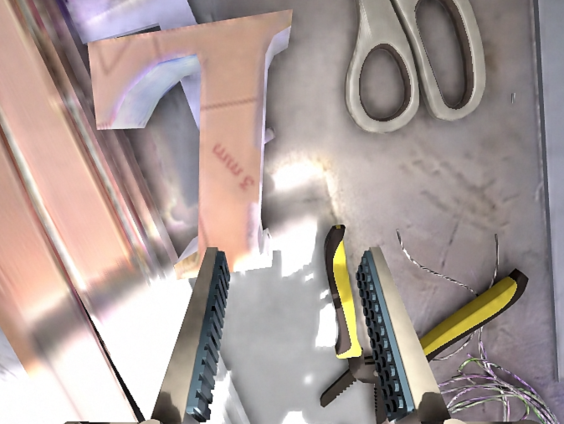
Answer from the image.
Tell me the distance from the camera to the cream-handled scissors at (391, 18). Round it.
15 centimeters

Depth reading at the brown plank at (110, 276)? Round it.
18 centimeters

I'd like the distance from the camera to the point at (76, 411). Round it.
20 centimeters

How much depth separates the point at (202, 38) from the point at (15, 314)? Round it.
5 centimeters

How far does the point at (286, 12) lie from the point of view of this shot? Round it.
12 centimeters

What's the camera depth reading for the point at (148, 52)? Round it.
12 centimeters

Range to the point at (271, 218)? Round it.
19 centimeters

Need depth of the point at (58, 242) from the camera. Round it.
17 centimeters

